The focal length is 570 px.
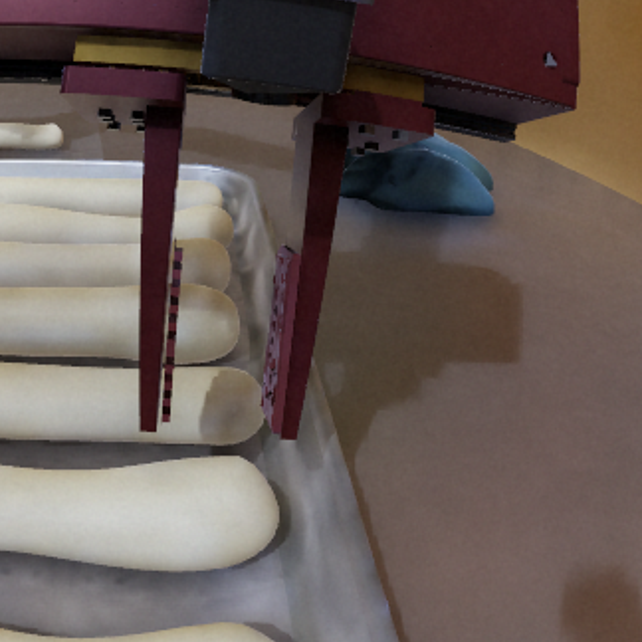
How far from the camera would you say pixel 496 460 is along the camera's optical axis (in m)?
0.23

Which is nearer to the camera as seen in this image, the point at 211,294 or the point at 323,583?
the point at 323,583

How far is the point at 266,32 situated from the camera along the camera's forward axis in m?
0.08

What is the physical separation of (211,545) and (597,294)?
372 mm

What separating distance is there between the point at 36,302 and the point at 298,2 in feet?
0.58

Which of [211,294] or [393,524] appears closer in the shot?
[393,524]

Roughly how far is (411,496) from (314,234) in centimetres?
11.6

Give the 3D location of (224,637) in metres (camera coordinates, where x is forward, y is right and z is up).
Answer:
(0.111, -0.019, -0.069)

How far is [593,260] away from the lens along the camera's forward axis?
48.1cm

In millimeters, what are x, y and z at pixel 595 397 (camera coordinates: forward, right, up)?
(280, 147, -41)

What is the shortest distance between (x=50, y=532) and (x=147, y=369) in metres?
0.06

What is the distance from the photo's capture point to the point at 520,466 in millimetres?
224

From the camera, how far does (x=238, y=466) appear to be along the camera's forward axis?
152 mm

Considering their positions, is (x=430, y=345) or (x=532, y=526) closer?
(x=532, y=526)

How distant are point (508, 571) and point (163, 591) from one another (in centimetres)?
11.2

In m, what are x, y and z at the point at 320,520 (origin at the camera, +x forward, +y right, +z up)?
(0.156, 0.001, -0.056)

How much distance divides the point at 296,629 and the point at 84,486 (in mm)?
69

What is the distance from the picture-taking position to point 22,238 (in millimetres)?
292

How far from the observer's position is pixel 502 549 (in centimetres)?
18.4

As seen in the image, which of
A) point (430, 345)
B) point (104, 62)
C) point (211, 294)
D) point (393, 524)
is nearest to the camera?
point (104, 62)

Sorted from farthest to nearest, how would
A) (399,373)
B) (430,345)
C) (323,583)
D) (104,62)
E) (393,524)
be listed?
1. (430,345)
2. (399,373)
3. (393,524)
4. (323,583)
5. (104,62)

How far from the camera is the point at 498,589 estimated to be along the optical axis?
168 mm

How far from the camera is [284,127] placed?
2.496ft
